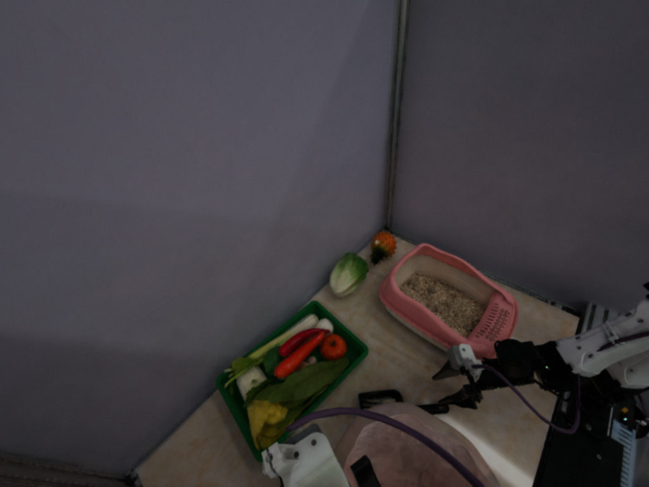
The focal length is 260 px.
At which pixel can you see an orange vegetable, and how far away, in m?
[280, 373], 0.684 m

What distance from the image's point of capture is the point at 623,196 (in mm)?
648

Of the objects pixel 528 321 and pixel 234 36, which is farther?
pixel 528 321

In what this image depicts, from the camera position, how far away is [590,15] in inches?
20.74

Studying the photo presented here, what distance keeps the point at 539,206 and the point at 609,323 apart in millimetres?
426

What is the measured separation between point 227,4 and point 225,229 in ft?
1.316

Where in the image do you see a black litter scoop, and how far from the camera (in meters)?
(371, 396), 0.706 meters

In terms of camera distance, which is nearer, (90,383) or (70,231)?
(70,231)

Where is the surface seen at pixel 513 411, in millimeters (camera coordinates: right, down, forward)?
(472, 418, 657)

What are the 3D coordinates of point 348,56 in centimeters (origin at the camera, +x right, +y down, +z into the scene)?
(6.1, -46.8, 65.7)

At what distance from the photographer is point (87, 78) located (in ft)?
1.138

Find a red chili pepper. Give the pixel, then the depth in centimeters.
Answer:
(300, 338), 76.0 centimeters

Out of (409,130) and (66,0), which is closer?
(66,0)

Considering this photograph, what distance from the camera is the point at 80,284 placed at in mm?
437

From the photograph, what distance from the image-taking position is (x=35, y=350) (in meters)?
0.429

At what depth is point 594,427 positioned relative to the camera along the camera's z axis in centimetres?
60.4

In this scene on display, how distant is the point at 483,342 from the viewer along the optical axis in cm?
69.7

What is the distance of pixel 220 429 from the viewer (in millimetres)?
698

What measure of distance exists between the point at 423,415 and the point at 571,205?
718 millimetres

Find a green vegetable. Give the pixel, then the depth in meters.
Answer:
(323, 375), 0.684 meters

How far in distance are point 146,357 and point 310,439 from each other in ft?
1.614
